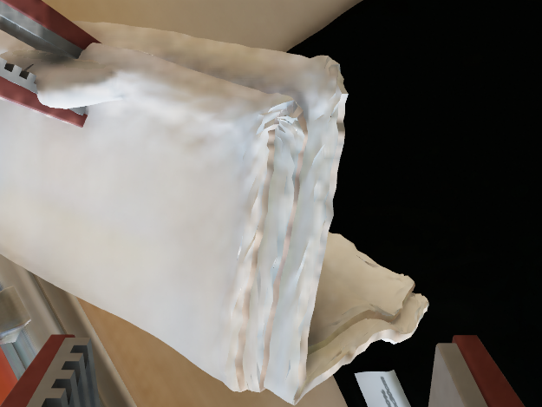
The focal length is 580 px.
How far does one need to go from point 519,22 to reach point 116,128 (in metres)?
0.202

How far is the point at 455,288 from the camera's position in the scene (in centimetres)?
32.5

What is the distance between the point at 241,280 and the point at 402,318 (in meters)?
0.079

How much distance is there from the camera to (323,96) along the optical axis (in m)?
0.120

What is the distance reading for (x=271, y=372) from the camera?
0.147 m

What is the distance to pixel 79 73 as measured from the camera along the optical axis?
0.143m

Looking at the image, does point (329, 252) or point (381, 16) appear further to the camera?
point (381, 16)

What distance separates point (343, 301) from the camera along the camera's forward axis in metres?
0.175

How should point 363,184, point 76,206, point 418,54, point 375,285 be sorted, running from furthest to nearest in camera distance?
point 363,184, point 418,54, point 375,285, point 76,206

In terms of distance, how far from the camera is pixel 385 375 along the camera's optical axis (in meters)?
0.375

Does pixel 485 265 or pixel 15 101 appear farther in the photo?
pixel 485 265

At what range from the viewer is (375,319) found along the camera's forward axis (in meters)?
0.176

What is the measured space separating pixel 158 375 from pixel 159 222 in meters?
0.495

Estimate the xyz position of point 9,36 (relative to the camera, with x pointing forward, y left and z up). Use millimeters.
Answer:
(174, 79, 50)

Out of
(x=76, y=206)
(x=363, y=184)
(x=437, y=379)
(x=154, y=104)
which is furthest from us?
(x=363, y=184)

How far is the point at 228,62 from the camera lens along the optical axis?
0.135 m

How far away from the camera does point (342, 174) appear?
1.188ft

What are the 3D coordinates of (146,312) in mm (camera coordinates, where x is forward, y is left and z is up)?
(167, 36, -32)

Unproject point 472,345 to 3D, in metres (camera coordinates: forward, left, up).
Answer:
(0.090, -0.031, -0.022)

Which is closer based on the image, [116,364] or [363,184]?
[363,184]

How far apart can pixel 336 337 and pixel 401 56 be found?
0.196 metres

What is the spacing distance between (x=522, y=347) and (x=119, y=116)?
0.833 ft

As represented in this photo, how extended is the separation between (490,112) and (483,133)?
1.1 cm
